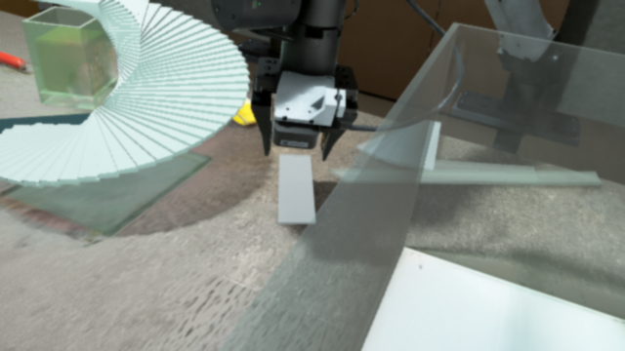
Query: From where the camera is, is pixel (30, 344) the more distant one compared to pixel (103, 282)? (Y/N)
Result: N
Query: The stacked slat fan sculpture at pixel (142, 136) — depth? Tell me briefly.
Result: Depth: 52.3 cm.
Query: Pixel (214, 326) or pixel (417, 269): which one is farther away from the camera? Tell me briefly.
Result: The more distant is pixel (417, 269).
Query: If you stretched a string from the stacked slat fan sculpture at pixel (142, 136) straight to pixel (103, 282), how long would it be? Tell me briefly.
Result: Approximately 15.6 cm.
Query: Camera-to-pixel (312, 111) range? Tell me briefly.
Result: Pixel (312, 111) sits about 44.0 cm away.
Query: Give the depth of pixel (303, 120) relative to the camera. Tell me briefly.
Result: I'd estimate 43.5 cm.
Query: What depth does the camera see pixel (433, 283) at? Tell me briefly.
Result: Close to 48.8 cm.
